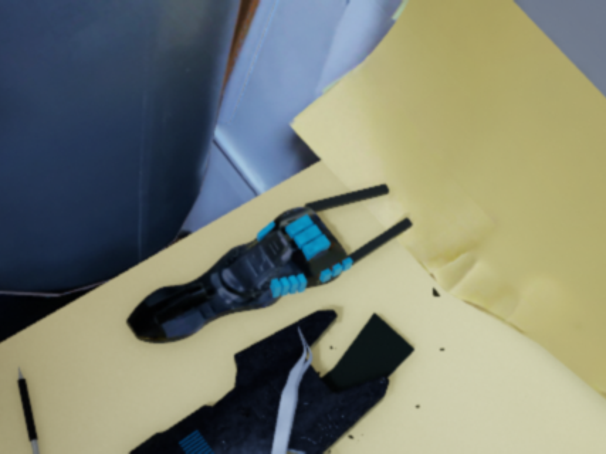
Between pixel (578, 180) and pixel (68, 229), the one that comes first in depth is pixel (578, 180).
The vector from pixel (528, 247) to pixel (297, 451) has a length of 257 millimetres.
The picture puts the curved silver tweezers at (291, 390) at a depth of 948 millimetres.
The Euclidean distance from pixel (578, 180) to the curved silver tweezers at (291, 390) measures 270 millimetres.
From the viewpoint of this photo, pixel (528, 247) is 1026 millimetres away.
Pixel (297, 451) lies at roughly 940 millimetres from the camera.
